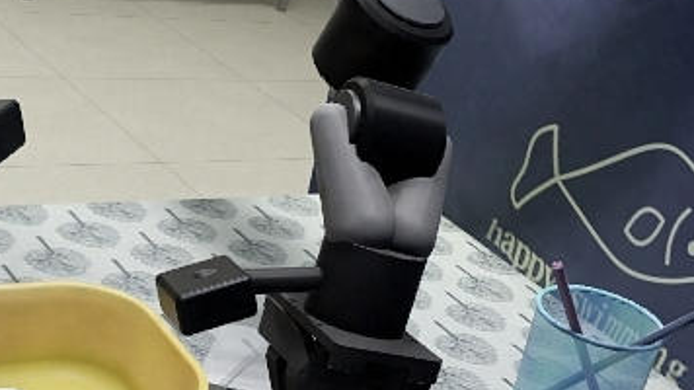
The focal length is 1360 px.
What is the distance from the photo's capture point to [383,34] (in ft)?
2.407

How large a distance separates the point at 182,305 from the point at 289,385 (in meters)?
0.083

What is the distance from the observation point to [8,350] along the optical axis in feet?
2.804

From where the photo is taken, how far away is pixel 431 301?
3.673ft

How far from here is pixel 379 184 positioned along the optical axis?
2.356 ft

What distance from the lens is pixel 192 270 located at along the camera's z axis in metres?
0.701

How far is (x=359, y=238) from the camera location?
0.706 meters

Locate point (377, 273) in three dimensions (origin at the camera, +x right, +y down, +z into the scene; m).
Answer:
(0.016, 0.041, 0.705)

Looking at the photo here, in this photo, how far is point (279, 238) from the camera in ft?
3.838

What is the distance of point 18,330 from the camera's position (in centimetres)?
85.5

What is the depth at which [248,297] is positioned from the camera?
26.95 inches

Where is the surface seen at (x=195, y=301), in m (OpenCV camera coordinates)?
(-0.075, 0.053, 0.673)

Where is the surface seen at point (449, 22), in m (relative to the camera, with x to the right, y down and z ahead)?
(0.057, -0.096, 0.763)
